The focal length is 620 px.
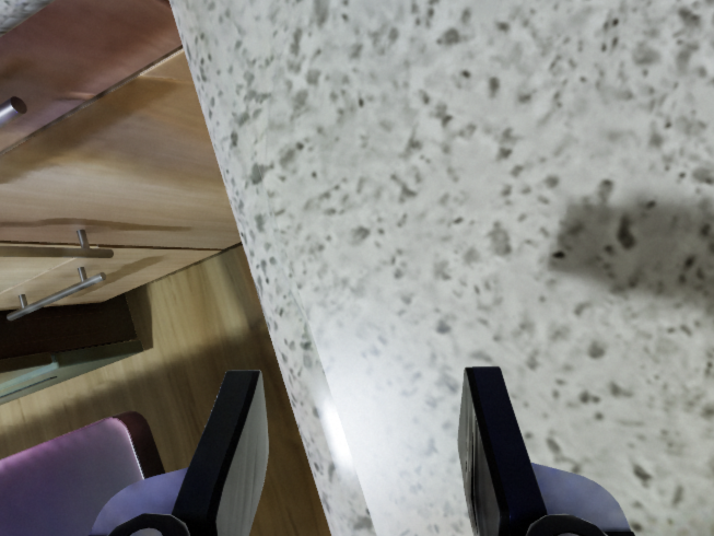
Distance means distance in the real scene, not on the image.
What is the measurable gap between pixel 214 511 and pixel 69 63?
0.42m

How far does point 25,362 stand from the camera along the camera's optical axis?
1.05 metres

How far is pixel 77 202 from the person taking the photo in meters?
0.68

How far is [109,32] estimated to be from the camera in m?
0.41

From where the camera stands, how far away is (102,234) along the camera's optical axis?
819 mm

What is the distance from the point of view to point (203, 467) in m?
0.10

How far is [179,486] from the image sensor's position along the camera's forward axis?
0.318 feet

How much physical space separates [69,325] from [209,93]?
104.8 cm

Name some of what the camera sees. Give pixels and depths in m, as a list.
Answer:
- drawer [145, 266]: 1.062 m

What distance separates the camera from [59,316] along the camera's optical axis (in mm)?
1156

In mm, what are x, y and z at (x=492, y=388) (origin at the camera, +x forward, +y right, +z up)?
(112, 25, -22)

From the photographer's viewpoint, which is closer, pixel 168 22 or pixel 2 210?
pixel 168 22

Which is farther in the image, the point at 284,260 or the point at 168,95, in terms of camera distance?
the point at 168,95

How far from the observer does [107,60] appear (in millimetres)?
436

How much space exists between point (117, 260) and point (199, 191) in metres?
0.27

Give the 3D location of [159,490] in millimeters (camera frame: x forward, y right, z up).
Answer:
(96, -31, -34)

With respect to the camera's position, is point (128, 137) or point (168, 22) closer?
point (168, 22)

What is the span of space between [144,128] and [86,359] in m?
0.75
